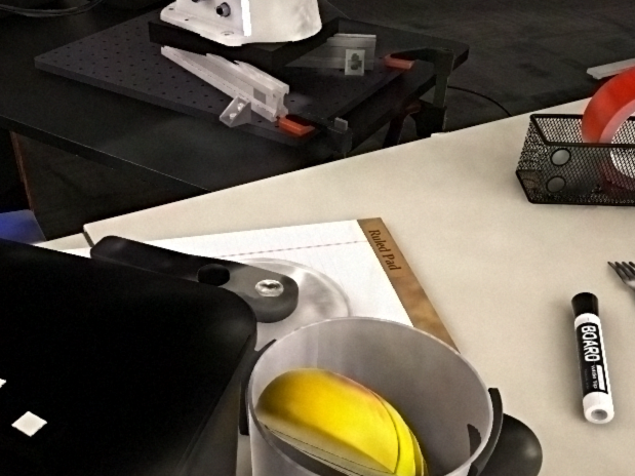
Depth-wise, the surface at column 556, row 148 exceeds the surface at column 330, row 365 by 23.8cm.
In the real scene, the surface at column 592, row 321 and the surface at column 27, row 4 are separated by 111.9cm, point to point.
The camera depth at the surface at column 27, row 4 is 125.7cm.
The camera sees the surface at column 495, row 193 at a depth of 69.6cm.
Seen from the camera, the surface at column 346, row 343 lies at a depth of 41.1cm.
The estimated distance from the surface at column 346, row 343 to the surface at column 556, row 148 is 33.9cm.
The distance of the surface at column 550, row 321 from the surface at column 495, row 193 is about 18.5cm.
